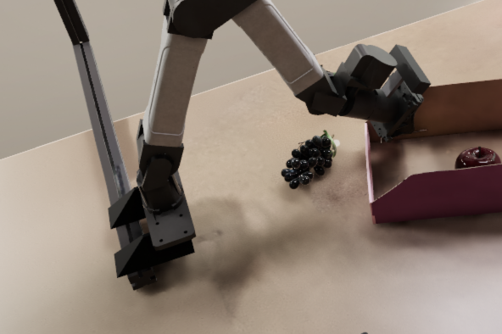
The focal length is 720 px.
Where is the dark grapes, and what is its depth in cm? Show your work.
Position in the image: (301, 172)
Edge pixels: (282, 175), (335, 144)
Size in pixels = sqrt((335 - 282)^2 + (175 - 144)^2) = 61 px
Real size ≈ 11.5 cm
Distance = focal length * real size / size in pixels = 720 * 11.5 / 61 = 135.7 cm
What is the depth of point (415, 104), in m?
1.20
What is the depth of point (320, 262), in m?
1.17
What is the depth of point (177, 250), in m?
1.18
